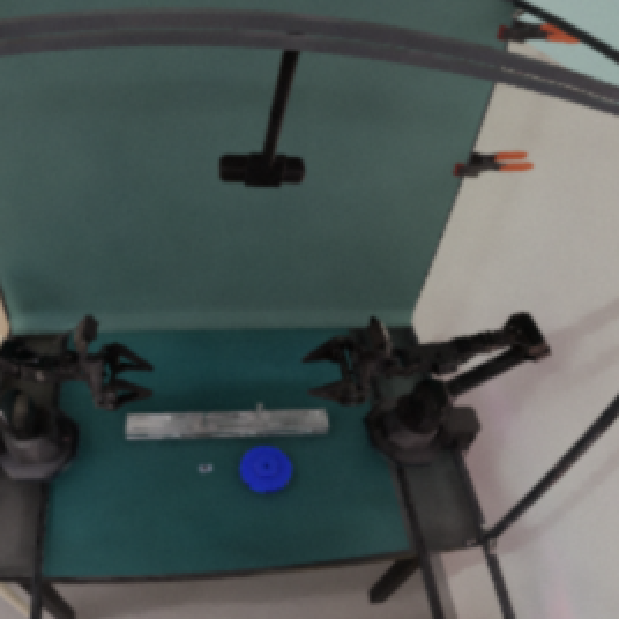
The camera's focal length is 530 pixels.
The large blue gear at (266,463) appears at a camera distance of 1.23 meters.
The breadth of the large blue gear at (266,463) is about 0.12 meters.
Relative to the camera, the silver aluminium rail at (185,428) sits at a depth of 1.27 meters.
